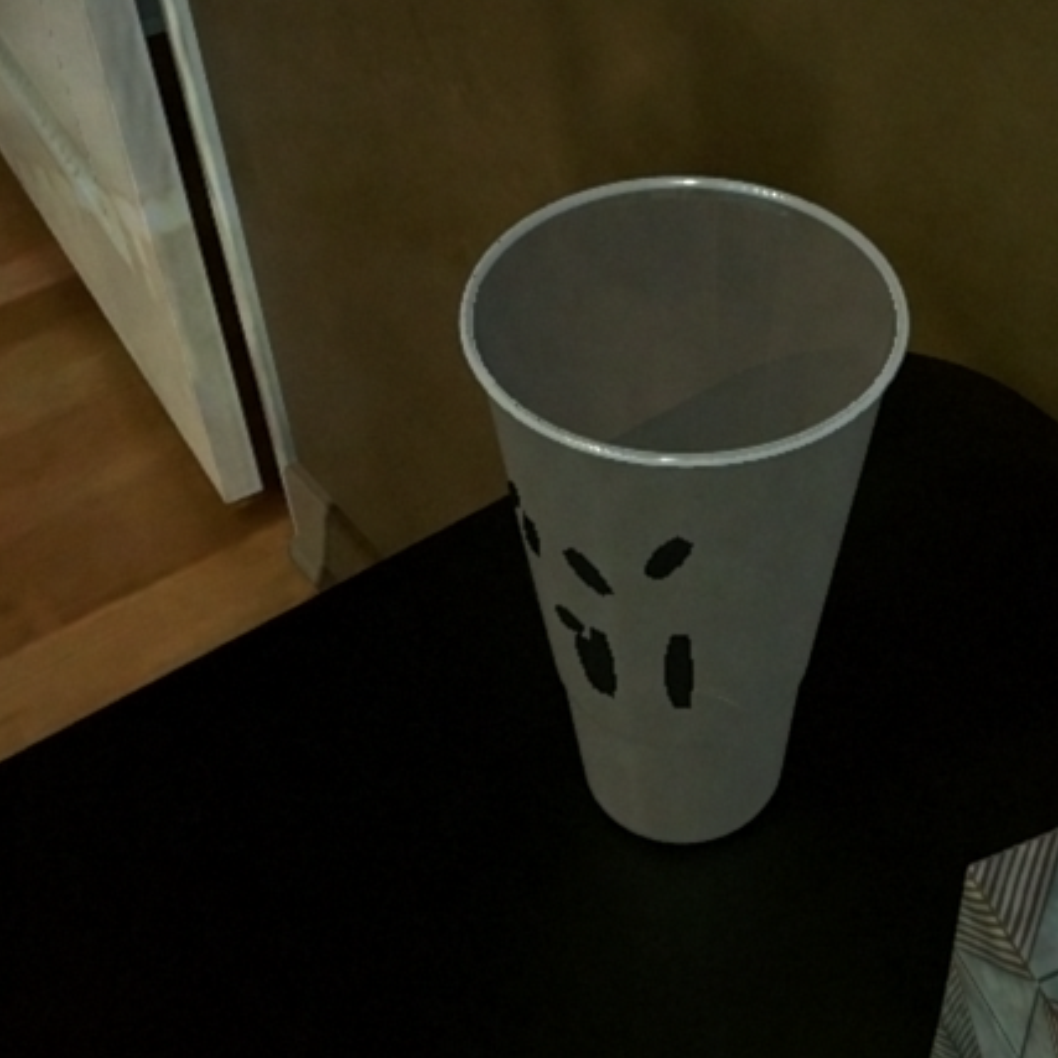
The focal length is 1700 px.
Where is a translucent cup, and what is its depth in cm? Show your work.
Location: (742, 330)
Endpoints: (571, 708), (726, 178)
Size in the image = √((726 − 571)² + (708 − 178)²) = 552 px
Real size ≈ 14.0 cm
Depth = focal length × real size / size in the image = 1700 × 14.0 / 552 = 43.1 cm
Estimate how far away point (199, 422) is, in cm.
146.2
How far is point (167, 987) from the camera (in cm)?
44.8
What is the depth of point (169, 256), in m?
1.33
